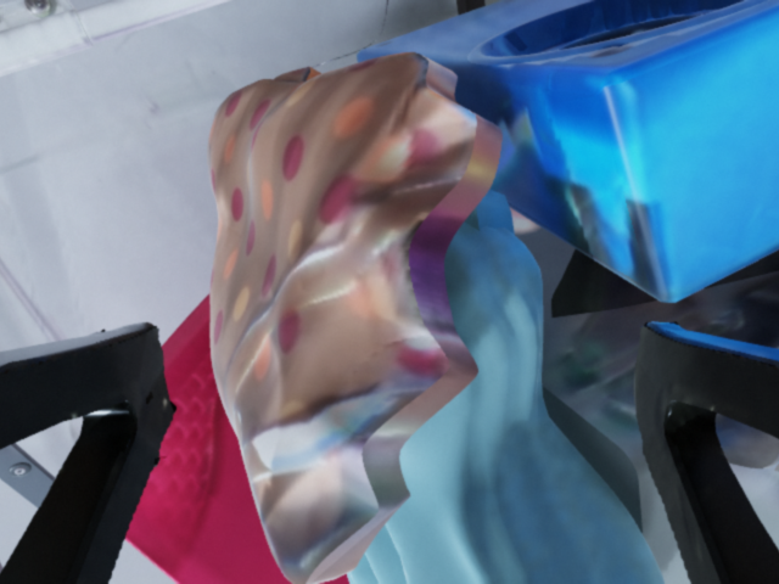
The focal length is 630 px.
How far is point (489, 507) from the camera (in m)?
0.15
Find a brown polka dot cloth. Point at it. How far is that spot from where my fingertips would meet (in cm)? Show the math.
Where the fingertips would meet: pixel (400, 361), depth ≈ 9.8 cm
Brown polka dot cloth: pixel (390, 201), depth ≈ 13.1 cm
Forward = object depth − fingertip depth = 13.1 − 9.8 = 3.3 cm
Right of the fingertips ≈ -0.2 cm
Down from the fingertips ≈ -3.0 cm
Total distance = √(forward² + right² + down²) = √(3.3² + (-0.2)² + (-3.0)²) = 4.5 cm
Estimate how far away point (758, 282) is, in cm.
20.2
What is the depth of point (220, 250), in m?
0.22
